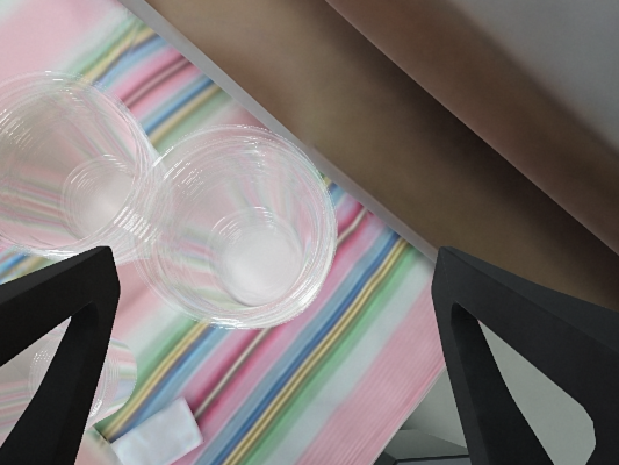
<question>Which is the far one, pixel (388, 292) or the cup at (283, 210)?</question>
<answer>Pixel (388, 292)</answer>
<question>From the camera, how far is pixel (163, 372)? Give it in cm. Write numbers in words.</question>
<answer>Twenty-eight centimetres</answer>
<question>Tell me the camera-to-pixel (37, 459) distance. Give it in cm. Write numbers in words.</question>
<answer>Nine centimetres</answer>
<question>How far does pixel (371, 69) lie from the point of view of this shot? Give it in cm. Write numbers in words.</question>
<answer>Twenty-three centimetres</answer>
